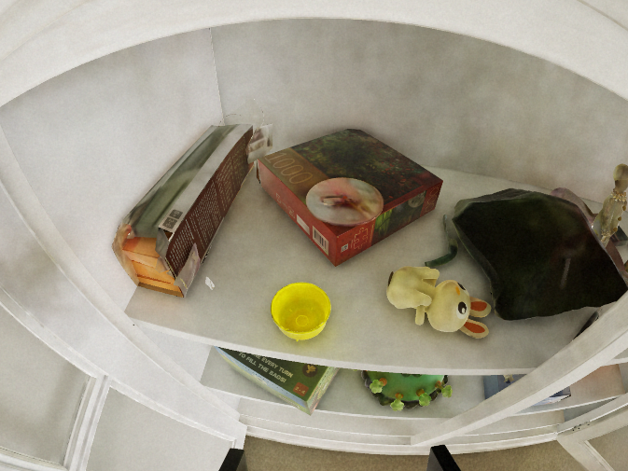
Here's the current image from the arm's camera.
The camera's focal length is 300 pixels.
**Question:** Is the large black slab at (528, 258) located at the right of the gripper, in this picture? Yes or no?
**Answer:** yes

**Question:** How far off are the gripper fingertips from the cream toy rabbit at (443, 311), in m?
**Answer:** 0.194

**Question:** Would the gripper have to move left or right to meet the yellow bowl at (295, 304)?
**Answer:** left

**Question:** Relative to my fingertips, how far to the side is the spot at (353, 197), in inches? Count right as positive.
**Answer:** +1.1

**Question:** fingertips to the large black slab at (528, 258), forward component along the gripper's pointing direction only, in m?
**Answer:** 0.160

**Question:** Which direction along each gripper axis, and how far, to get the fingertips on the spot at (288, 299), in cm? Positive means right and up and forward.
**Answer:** (-4.6, +5.3, +18.7)

